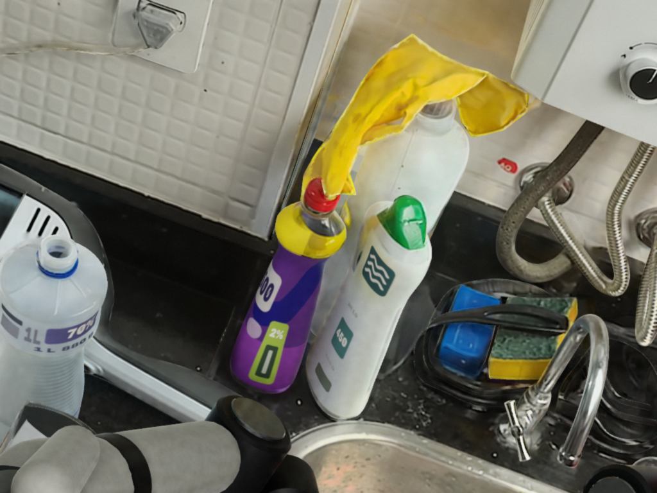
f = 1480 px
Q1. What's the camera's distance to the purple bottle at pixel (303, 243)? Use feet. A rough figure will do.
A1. 4ft

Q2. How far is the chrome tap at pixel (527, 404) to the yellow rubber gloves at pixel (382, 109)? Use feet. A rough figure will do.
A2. 1ft

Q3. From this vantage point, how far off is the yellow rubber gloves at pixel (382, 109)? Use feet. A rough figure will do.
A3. 4ft

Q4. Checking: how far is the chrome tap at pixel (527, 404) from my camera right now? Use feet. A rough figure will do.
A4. 5ft

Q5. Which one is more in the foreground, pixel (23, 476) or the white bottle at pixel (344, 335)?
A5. pixel (23, 476)

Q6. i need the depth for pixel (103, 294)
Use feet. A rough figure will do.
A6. 4ft

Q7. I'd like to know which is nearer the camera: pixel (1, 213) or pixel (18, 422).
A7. pixel (18, 422)

